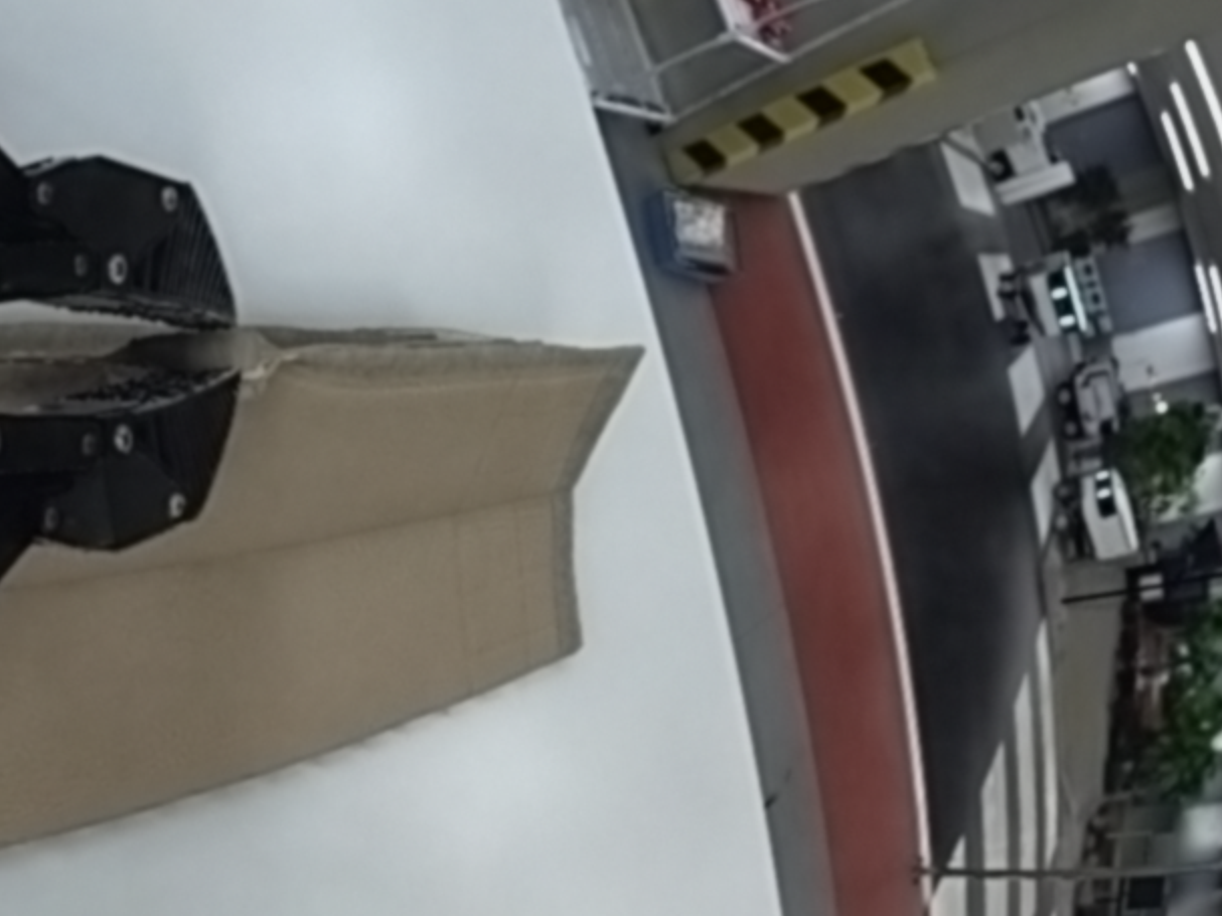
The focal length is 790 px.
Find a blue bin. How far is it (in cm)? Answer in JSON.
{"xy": [711, 242], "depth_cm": 198.8}
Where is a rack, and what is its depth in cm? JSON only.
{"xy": [619, 71], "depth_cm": 196.3}
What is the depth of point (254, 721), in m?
0.25
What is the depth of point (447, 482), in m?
0.30
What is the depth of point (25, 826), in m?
0.18
